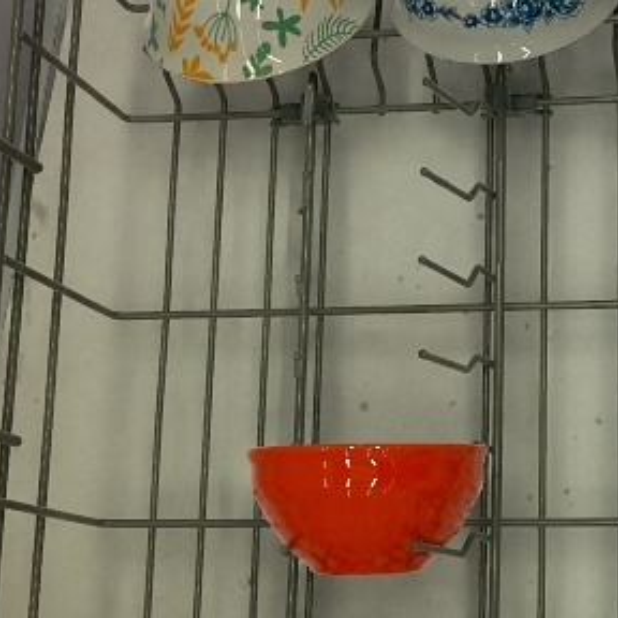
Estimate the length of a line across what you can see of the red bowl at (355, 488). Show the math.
Physical size ≈ 9.6 cm
Edge pixels: (259, 508), (472, 508)
Size in pixels = 472 − 259 = 213 px
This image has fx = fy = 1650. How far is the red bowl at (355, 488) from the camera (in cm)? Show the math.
Depth = focal length × physical size / size in pixels = 1650 × 9.6 / 213 = 74.4 cm
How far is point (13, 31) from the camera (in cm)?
77.0
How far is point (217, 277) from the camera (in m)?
0.86
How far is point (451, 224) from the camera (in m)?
0.89
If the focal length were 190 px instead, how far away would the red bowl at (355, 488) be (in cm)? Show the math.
Depth = focal length × physical size / size in pixels = 190 × 9.6 / 213 = 8.6 cm
